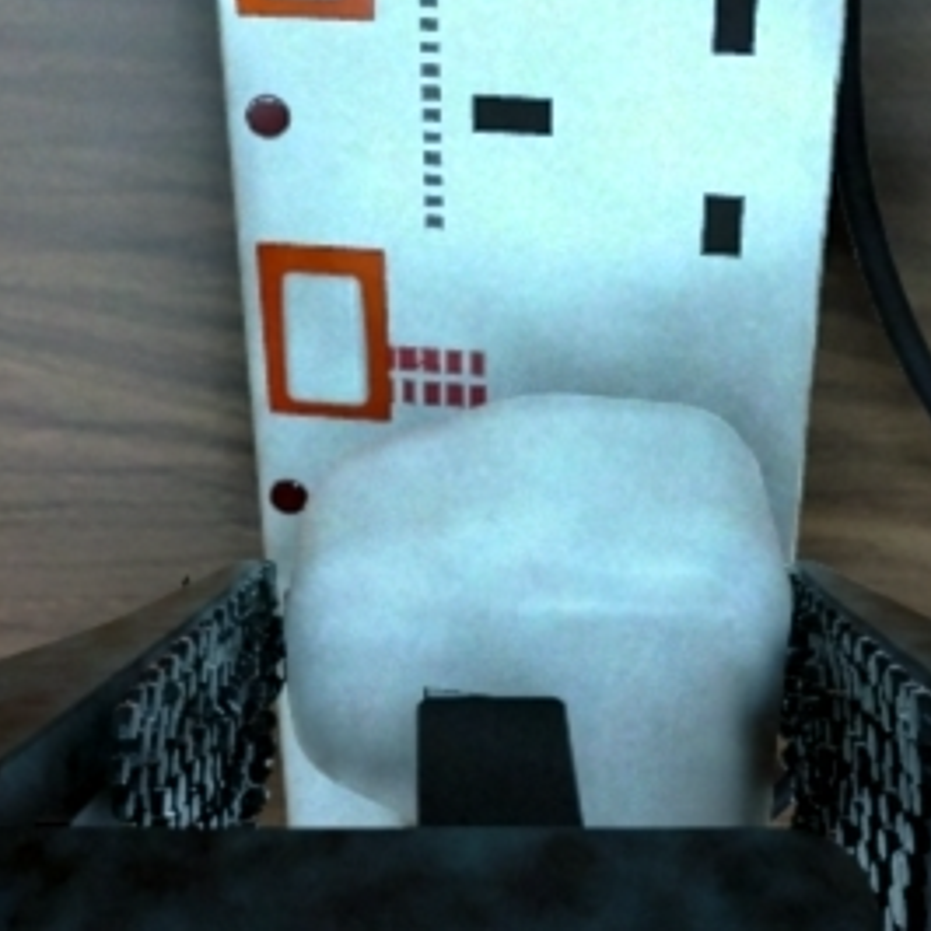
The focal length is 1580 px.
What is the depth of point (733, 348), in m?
0.170
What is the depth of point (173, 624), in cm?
13.2
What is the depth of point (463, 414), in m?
0.172
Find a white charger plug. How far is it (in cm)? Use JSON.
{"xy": [656, 547], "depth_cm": 14.5}
